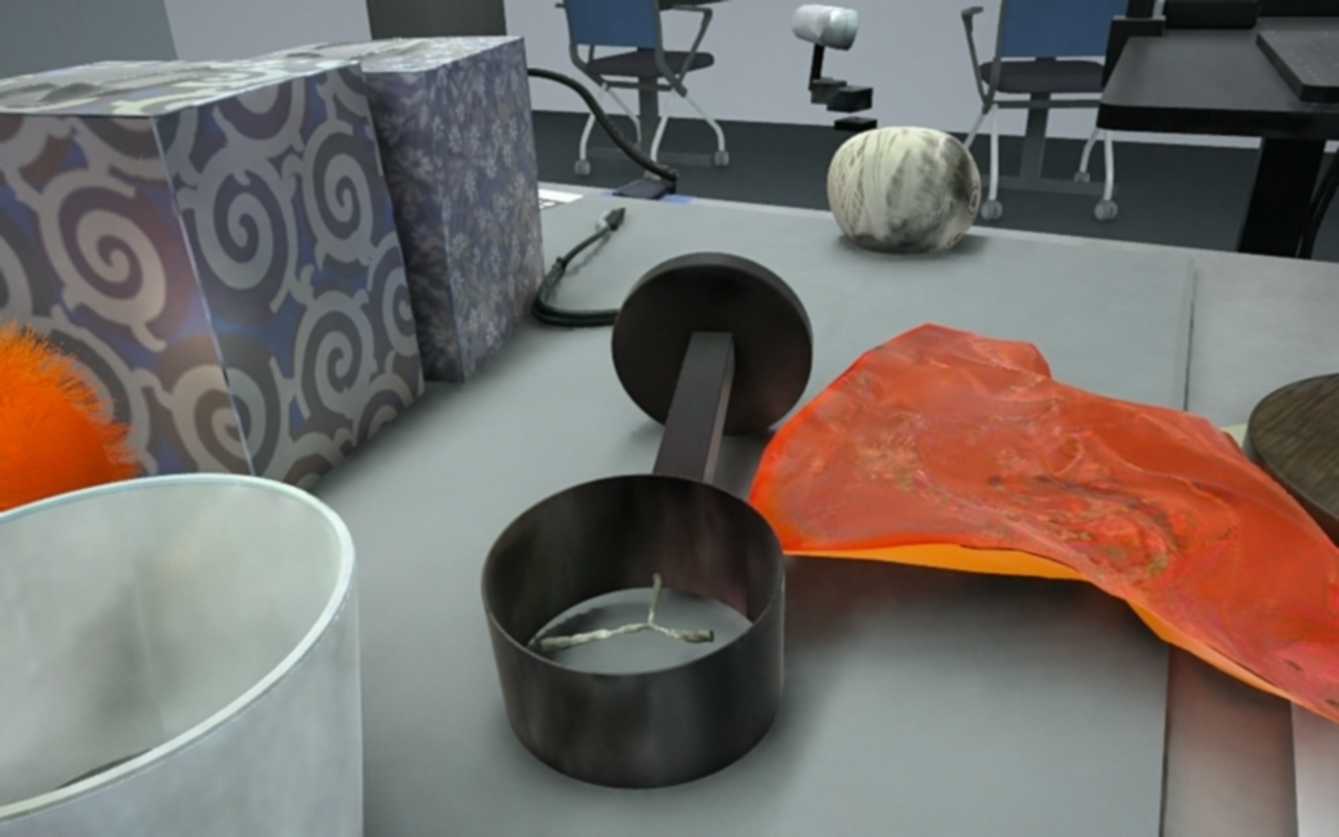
Operator: What gripper opening do I need for the twine ball at [922, 205]?
A. 158 millimeters
B. 86 millimeters
Robot: B
Operator: If I'm looking through this camera, how far away is the twine ball at [922, 205]?
A. 536 millimeters
B. 274 millimeters
Robot: A
